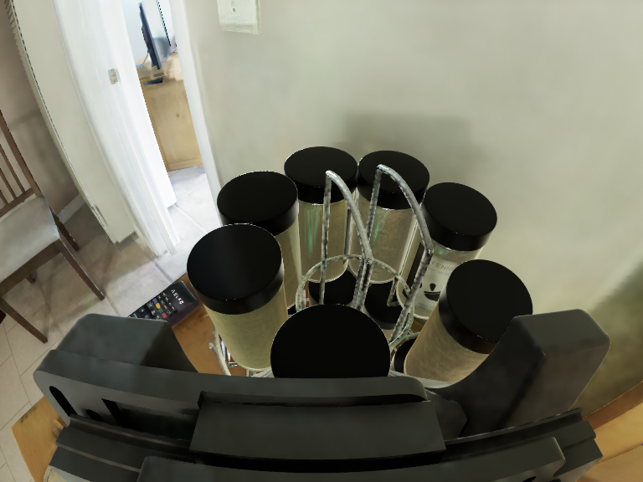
what depth is the chair at [24, 252] at
Report lengths in cm. Just the number.
94.9
What's the distance from my viewpoint to the seasoning rack at [359, 294]? Report lengths in cm. Just the number.
13.7
Is point [573, 346] nearer to the camera than point [59, 314], or the other way round?
point [573, 346]
How far does the chair at [24, 252] sit from point [59, 314]? Report lengths in cm. Just the number.
49.3
please estimate depth for point [92, 64]
Report lengths in cm. Just the number.
80.4
How far is point [423, 11] from where the picture was taken? Report lengths in cm. Just the number.
18.8
Point [77, 148] — depth? Report lengths in cm. Just the number.
111.2
Of point [211, 330] and point [244, 199], which has the smaller depth?
point [244, 199]
